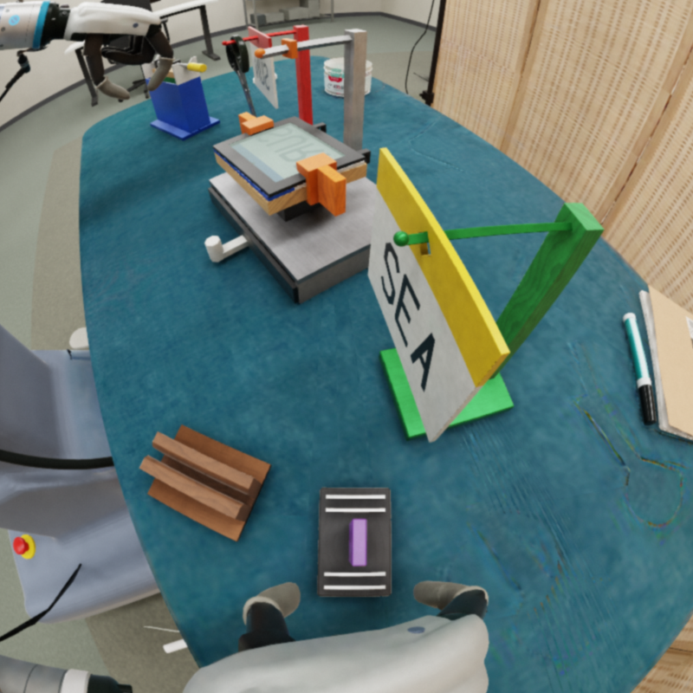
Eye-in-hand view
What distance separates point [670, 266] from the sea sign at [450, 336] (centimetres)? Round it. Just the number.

90

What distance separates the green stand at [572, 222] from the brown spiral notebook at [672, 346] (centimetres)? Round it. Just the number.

36

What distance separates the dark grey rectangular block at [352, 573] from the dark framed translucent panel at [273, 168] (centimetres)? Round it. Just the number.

35

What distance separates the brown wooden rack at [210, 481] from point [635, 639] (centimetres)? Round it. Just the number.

44

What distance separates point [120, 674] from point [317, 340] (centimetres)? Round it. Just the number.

119

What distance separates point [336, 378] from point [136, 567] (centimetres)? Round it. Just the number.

59

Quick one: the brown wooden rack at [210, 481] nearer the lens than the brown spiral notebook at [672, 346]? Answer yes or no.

Yes

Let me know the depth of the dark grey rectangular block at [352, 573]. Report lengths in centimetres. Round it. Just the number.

23

